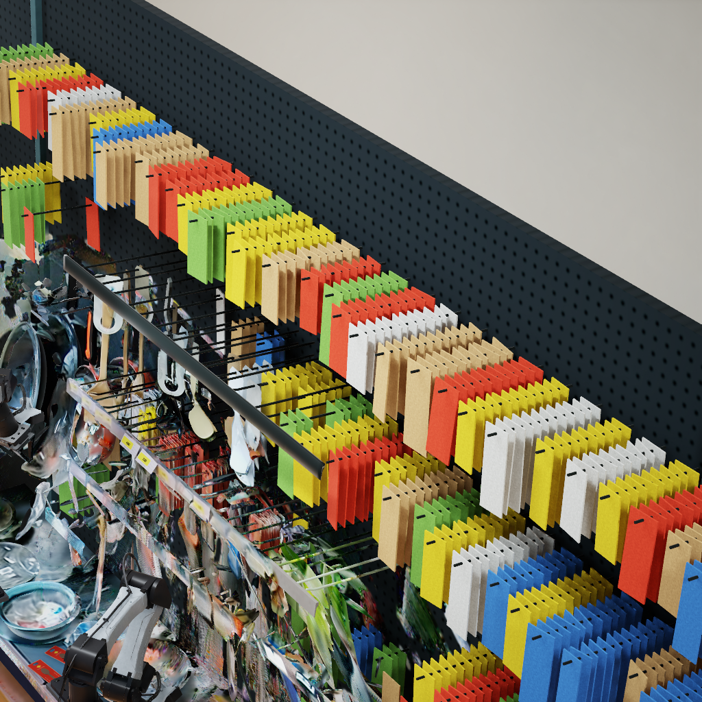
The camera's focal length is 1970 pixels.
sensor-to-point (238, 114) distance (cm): 446
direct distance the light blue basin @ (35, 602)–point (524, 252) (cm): 235
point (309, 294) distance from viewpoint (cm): 402
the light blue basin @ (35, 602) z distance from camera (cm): 552
